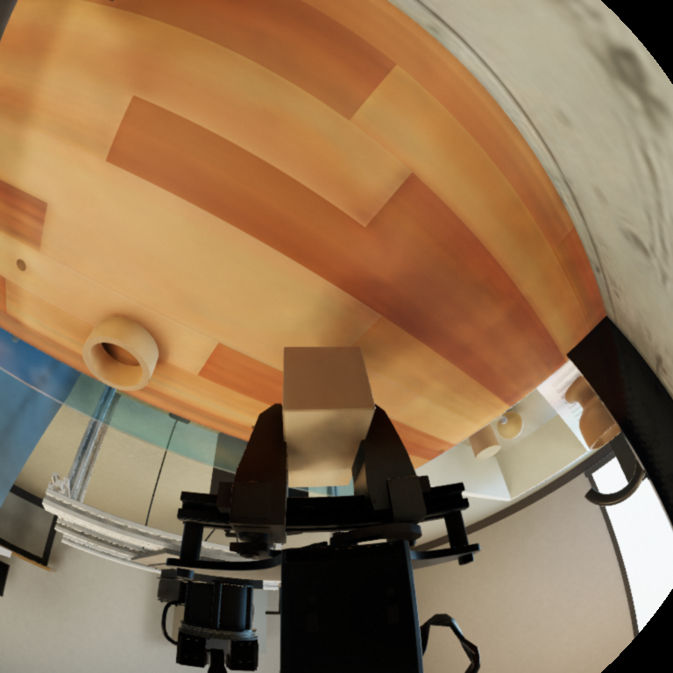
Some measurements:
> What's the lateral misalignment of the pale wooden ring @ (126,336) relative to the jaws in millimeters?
93 left
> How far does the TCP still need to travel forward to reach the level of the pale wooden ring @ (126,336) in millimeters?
31
